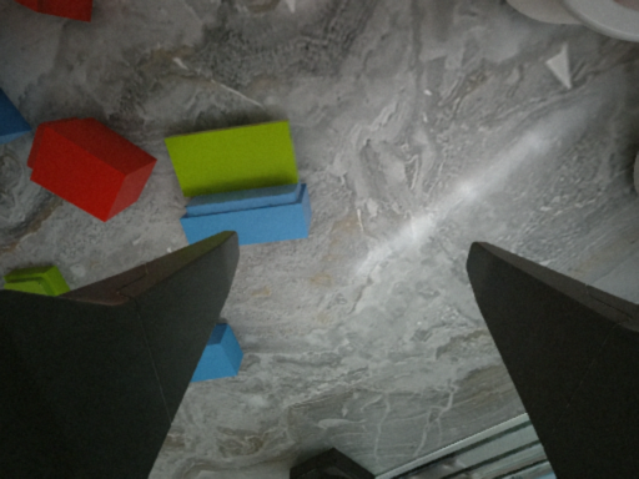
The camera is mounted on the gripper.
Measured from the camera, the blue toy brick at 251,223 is 7 inches away.
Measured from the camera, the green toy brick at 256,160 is 7 inches away.
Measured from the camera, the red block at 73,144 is 6 inches away.
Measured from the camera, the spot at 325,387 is 11 inches away.
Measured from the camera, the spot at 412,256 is 8 inches away.
